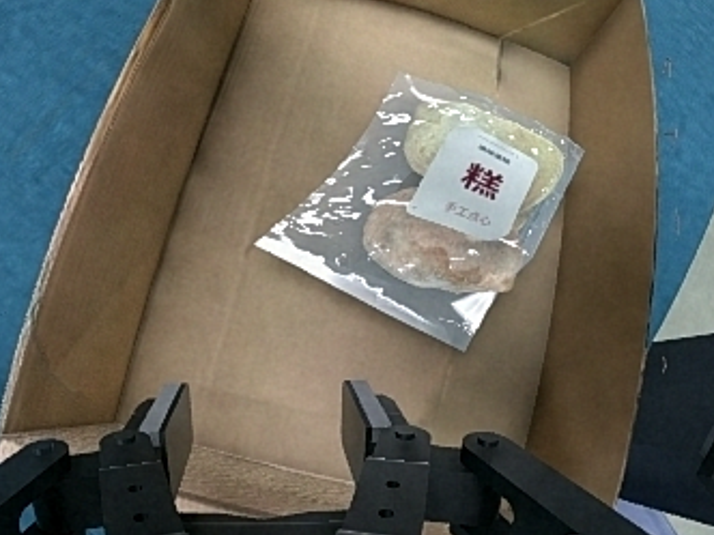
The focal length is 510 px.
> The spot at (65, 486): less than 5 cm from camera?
No.
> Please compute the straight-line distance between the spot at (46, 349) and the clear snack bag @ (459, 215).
Somewhere around 22.7 cm.
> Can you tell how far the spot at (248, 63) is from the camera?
Looks like 34.1 cm.
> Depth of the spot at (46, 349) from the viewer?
Its depth is about 19.3 cm.
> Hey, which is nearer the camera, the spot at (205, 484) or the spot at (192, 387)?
The spot at (205, 484) is nearer the lens.
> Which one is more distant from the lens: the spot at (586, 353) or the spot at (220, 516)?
the spot at (586, 353)
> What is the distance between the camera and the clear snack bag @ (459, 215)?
Approximately 29.2 cm.
